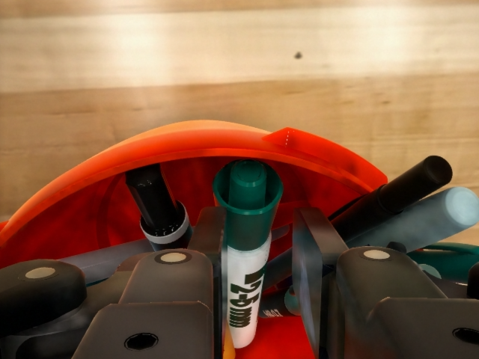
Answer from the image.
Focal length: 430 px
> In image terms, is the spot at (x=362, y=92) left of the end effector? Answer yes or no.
No.
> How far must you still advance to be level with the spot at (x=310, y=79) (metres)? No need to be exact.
About 0.07m.
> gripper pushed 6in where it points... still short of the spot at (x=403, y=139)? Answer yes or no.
No.
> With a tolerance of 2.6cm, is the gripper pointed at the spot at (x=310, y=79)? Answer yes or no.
No.
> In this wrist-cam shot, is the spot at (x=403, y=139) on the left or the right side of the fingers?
Right.
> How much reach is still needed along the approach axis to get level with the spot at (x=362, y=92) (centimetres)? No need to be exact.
About 7cm.
